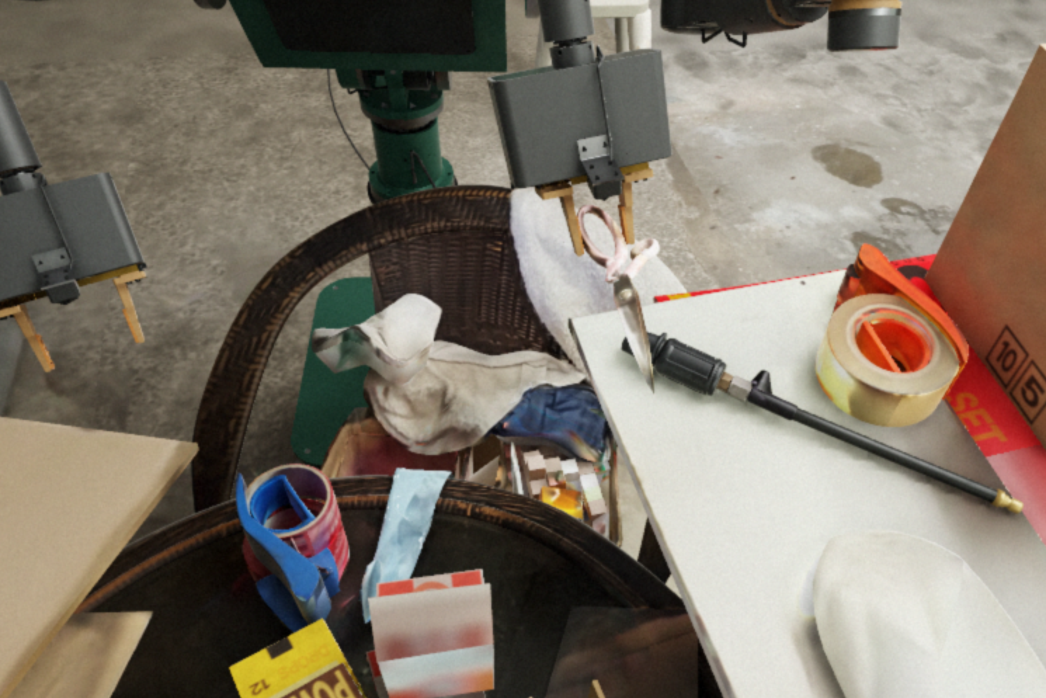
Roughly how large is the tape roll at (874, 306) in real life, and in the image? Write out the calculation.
Actual size ≈ 14.2 cm
Opposite edges: (830, 400), (928, 295)
Apparent size = √((928 - 830)² + (400 - 295)²) = 144 px
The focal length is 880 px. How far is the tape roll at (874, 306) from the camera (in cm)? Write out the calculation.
Depth = focal length × actual size / apparent size = 880 × 14.2 / 144 = 86.8 cm
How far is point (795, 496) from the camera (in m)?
0.763
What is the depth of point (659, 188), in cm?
261.2
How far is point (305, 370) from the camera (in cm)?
171.4
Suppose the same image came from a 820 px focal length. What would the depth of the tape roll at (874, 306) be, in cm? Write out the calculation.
Depth = focal length × actual size / apparent size = 820 × 14.2 / 144 = 80.9 cm
